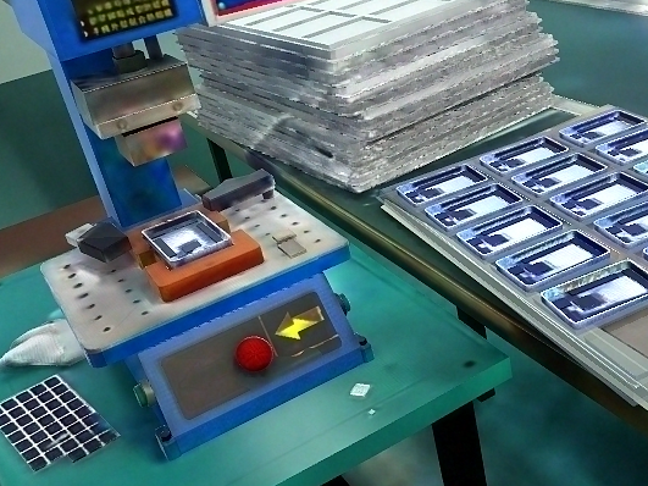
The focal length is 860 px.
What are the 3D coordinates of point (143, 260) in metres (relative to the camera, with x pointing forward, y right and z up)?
(0.908, -0.183, -0.019)

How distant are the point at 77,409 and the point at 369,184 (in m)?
0.456

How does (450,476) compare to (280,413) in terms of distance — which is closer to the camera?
(280,413)

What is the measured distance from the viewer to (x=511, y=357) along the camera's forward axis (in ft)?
6.655

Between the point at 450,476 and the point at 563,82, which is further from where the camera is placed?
the point at 563,82

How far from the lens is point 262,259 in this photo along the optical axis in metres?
0.865

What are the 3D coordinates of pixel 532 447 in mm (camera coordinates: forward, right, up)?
(1741, 434, -427)

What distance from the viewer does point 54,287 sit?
91.8 centimetres

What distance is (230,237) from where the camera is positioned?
34.41 inches

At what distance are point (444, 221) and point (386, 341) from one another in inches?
6.60

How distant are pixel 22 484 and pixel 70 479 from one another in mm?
46

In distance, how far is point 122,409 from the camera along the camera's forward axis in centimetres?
88.5

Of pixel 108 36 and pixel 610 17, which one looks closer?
pixel 108 36

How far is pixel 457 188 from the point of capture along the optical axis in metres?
1.038

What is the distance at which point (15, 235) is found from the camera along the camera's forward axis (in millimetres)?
1531

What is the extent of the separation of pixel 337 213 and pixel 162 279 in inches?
12.92

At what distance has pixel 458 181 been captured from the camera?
1.056 metres

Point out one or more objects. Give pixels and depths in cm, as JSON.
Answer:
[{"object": "press ram", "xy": [144, 123], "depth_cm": 83.0}, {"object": "white rag", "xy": [56, 336], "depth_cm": 100.6}]
